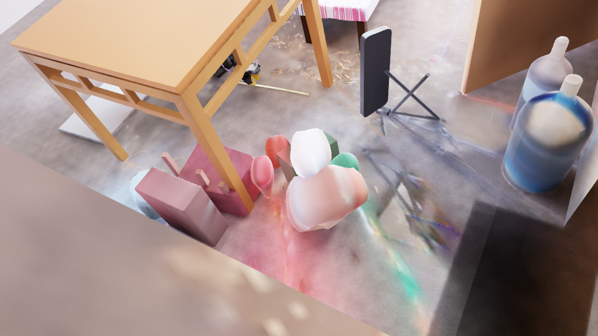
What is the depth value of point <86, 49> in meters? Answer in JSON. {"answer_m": 1.48}
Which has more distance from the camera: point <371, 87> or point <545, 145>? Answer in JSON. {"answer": "point <371, 87>"}
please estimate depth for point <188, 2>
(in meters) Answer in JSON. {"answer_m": 1.53}
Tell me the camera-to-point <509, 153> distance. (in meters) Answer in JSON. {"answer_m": 1.62}
